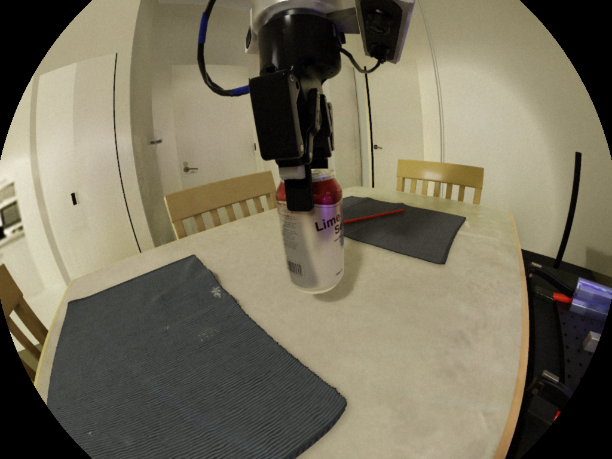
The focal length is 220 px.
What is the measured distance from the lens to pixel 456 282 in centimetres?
27.1

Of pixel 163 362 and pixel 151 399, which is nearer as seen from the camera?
pixel 151 399

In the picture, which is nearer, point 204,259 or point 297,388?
point 297,388

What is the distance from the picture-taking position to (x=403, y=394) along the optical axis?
0.138 m

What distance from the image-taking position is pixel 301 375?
0.172 m

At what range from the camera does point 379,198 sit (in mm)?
779

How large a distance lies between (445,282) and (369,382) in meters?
0.205

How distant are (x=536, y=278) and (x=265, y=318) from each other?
52.2 cm

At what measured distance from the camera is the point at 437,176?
816 mm

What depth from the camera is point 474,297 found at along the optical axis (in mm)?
232

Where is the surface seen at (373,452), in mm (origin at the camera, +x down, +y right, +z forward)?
(166, 50, 93)

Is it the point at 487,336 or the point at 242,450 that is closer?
the point at 242,450

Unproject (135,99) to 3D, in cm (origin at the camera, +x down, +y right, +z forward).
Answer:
(-105.6, -138.2, 114.2)

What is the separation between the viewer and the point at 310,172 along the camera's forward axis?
0.163 m

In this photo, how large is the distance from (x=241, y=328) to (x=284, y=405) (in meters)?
0.115

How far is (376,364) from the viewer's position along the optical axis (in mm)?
176

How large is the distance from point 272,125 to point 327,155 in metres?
0.103
